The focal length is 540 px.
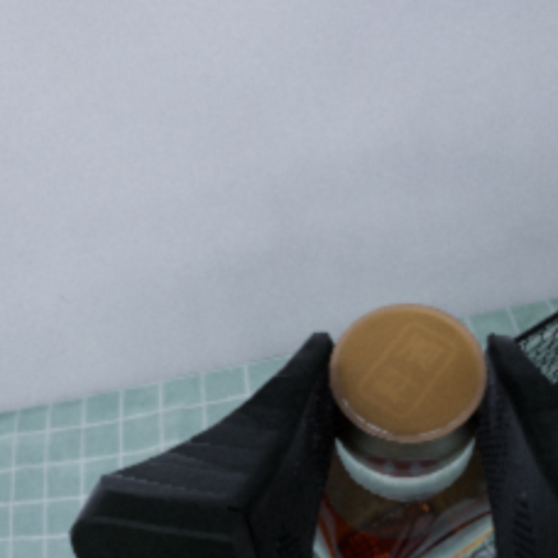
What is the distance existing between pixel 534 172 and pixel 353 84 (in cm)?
17.1

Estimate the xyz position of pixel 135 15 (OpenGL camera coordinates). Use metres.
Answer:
(-0.084, 0.143, -0.266)

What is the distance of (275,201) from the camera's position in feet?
1.266

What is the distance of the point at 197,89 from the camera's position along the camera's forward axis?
1.011 feet

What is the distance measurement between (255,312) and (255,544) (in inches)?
16.86

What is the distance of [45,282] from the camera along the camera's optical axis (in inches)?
16.61

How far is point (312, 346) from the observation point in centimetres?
11.2

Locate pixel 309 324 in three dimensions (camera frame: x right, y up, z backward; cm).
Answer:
(2.9, -4.3, -51.1)

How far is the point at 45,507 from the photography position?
494 millimetres

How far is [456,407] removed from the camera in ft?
0.319

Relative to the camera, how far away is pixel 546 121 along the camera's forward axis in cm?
34.1

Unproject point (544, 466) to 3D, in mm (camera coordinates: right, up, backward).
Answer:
(34, -25, -61)

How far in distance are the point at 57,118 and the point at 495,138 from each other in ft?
0.968

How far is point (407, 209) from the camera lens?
403 mm

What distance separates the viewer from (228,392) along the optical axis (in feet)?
1.747

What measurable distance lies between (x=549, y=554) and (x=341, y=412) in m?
0.054
